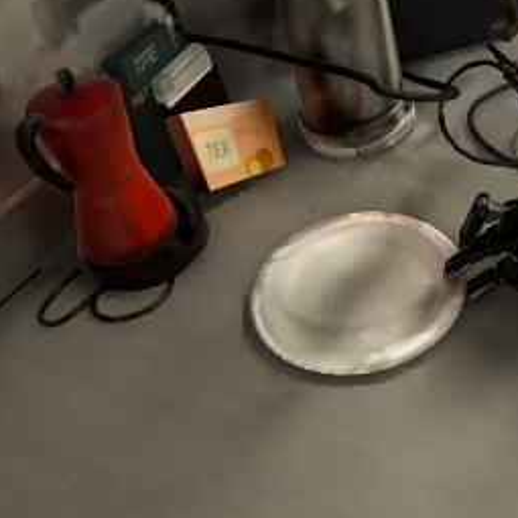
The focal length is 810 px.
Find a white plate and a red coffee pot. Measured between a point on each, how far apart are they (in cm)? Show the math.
White plate: at (354, 289), depth ≈ 88.3 cm
Red coffee pot: at (92, 141), depth ≈ 80.3 cm
Difference in the image plane ≈ 30.1 cm
Depth difference = 88.3 − 80.3 = 8.0 cm
Total distance = √(difference in the image plane² + depth difference²) = √(30.1² + 8.0²) = 31.1 cm
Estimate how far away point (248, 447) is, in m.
0.758
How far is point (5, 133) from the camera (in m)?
0.892
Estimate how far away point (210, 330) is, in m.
0.870
